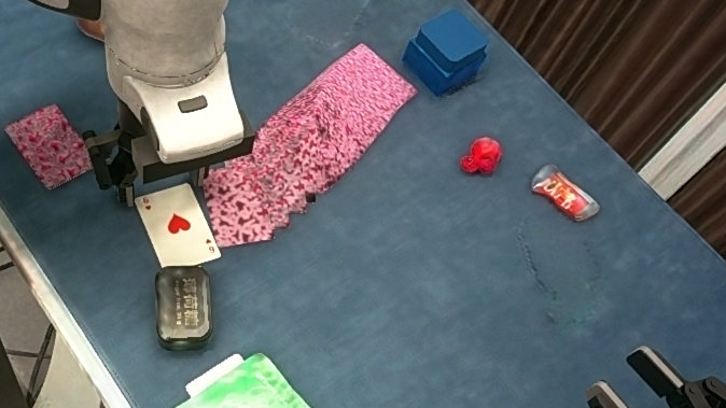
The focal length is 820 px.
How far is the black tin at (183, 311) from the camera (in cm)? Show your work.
Real size ≈ 7.6 cm
Endpoints: (182, 266), (185, 350)
Apparent size = √((185 - 182)² + (350 - 266)²) = 84 px
Distance from the camera = focal length × real size / apparent size = 820 × 7.6 / 84 = 74.2 cm
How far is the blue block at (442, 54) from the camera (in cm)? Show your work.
Real size ≈ 8.0 cm
Endpoints: (419, 79), (473, 24)
Apparent size = √((473 - 419)² + (79 - 24)²) = 77 px
Distance from the camera = focal length × real size / apparent size = 820 × 8.0 / 77 = 85.2 cm
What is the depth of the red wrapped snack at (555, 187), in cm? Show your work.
Real size ≈ 7.0 cm
Endpoints: (537, 172), (588, 217)
Apparent size = √((588 - 537)² + (217 - 172)²) = 68 px
Distance from the camera = focal length × real size / apparent size = 820 × 7.0 / 68 = 84.4 cm
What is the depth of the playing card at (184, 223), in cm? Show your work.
Real size ≈ 5.7 cm
Endpoints: (150, 238), (204, 216)
Apparent size = √((204 - 150)² + (238 - 216)²) = 58 px
Distance from the camera = focal length × real size / apparent size = 820 × 5.7 / 58 = 80.6 cm
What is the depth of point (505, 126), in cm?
89.0
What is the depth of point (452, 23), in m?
0.88
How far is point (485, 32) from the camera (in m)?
0.95
